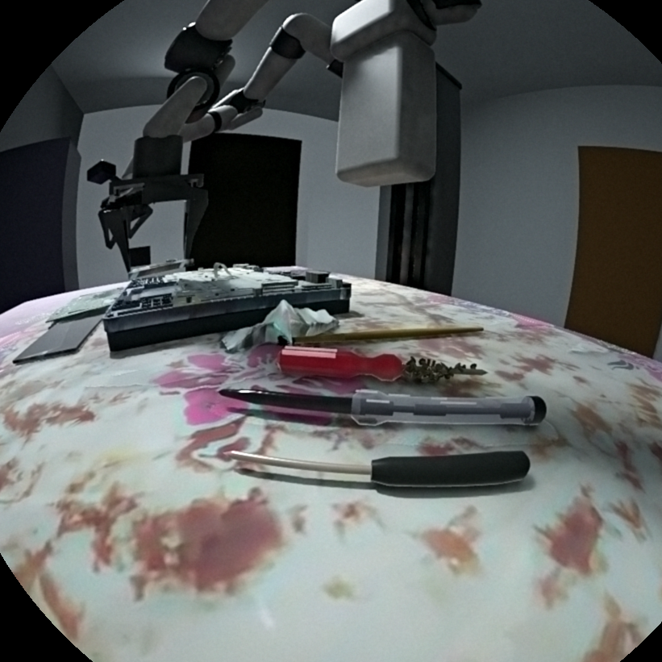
Input: Along the viewing direction, how far away is the open laptop chassis at column 247, row 295?
[1] 39 cm
[2] 21 cm
Output: 2
Input: Along the viewing direction, how far away is the black handled small screwdriver at column 410, row 474?
[1] 13 cm
[2] 9 cm
[3] 7 cm
[4] 19 cm
Output: 3
Input: Along the viewing direction, how far away is the crumpled white tissue at column 287, row 323?
[1] 18 cm
[2] 10 cm
[3] 33 cm
[4] 61 cm
Output: 1
Input: Along the viewing direction, how far away is the spot at pixel column 244, row 395?
[1] 7 cm
[2] 10 cm
Output: 2
Input: Along the viewing direction, how far away is the red handled screwdriver at column 351, row 365?
[1] 23 cm
[2] 13 cm
[3] 7 cm
Output: 2
Input: Along the viewing direction, how far away is the clear handled thin screwdriver at column 459, row 411?
[1] 3 cm
[2] 9 cm
[3] 5 cm
Output: 2
Input: From where the camera sits, does the spot at pixel column 222, row 309 lie nearer than the spot at pixel column 408, row 26?
[1] No
[2] Yes
Output: 2
Input: Would the spot at pixel column 451, row 206 be more than 30 cm from the camera in this shot?
[1] Yes
[2] No
Output: 1
